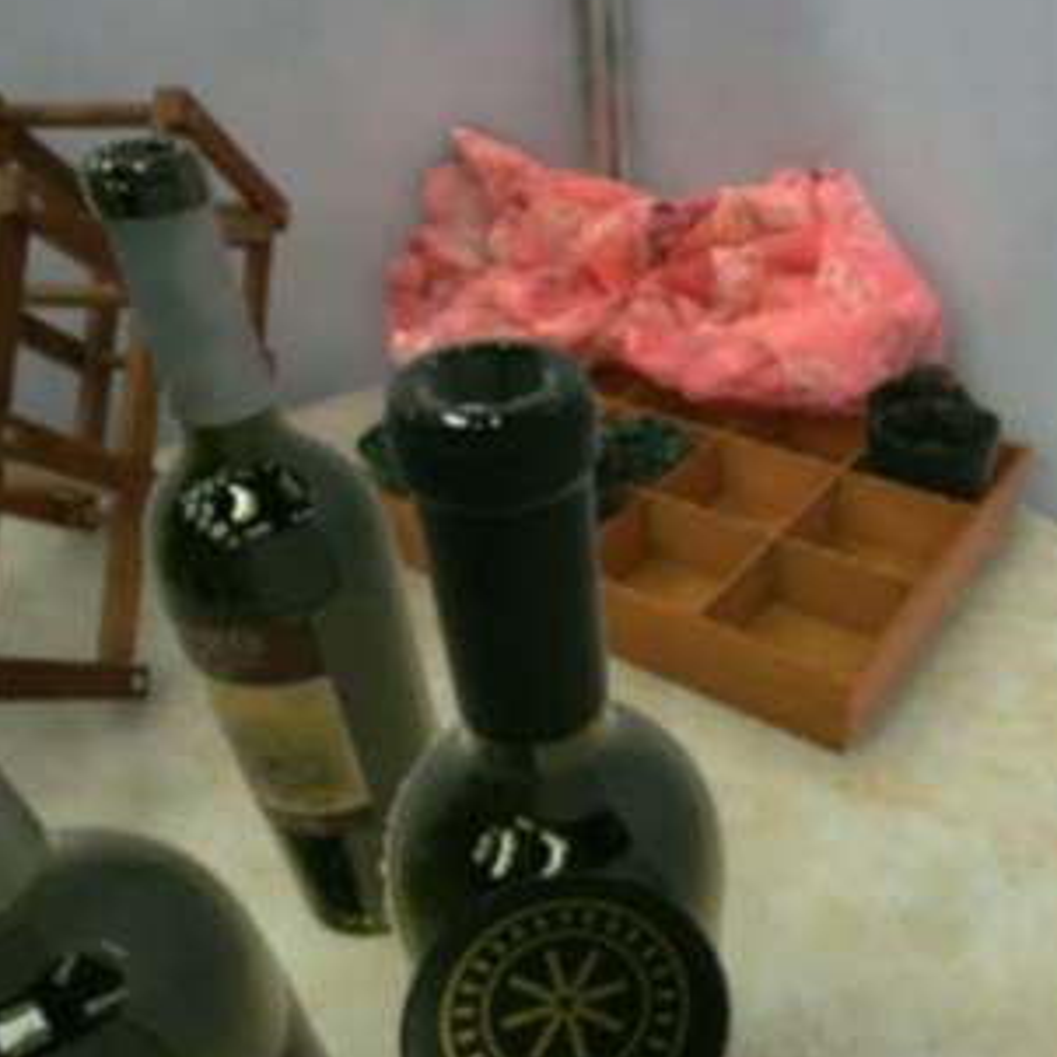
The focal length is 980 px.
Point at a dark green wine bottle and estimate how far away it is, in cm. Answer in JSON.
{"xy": [323, 666], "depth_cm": 30.9}
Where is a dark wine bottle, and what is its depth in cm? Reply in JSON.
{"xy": [526, 796], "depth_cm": 17.8}
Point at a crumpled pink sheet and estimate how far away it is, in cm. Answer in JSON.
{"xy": [778, 285], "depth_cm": 61.8}
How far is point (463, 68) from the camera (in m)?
0.764
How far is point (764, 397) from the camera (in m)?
0.631
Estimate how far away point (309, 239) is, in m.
0.765
